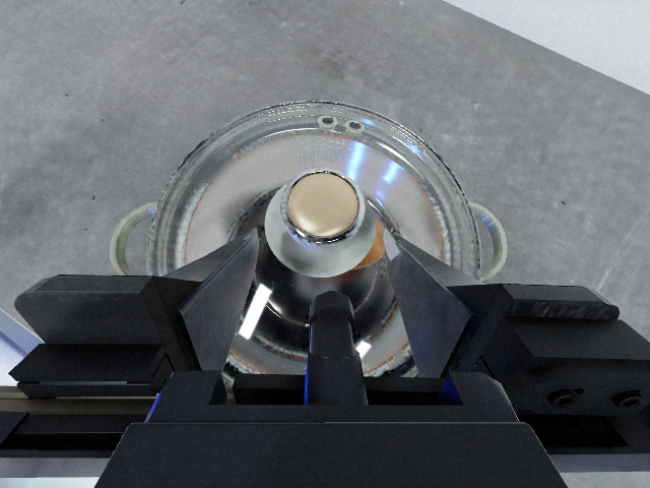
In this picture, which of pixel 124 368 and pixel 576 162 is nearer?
pixel 124 368

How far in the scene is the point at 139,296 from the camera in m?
0.056

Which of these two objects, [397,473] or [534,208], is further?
[534,208]

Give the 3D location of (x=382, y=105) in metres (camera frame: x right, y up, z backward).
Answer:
(0.089, 0.212, -0.399)

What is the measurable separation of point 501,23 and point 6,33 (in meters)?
0.811

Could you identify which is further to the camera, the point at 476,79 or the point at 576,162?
the point at 476,79

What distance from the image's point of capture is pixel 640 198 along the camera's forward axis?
37.2cm

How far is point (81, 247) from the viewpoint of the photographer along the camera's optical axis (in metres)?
0.314

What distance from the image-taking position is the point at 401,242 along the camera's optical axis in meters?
0.119

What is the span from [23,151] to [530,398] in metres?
0.551

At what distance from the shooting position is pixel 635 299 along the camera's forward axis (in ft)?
1.078

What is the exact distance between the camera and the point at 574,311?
6.1cm

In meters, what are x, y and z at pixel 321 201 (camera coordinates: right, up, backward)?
(-0.001, 0.022, -0.135)

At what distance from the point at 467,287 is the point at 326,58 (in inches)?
18.40

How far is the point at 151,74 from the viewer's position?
394mm

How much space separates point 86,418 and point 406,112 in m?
0.451

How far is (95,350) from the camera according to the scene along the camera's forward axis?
0.062m
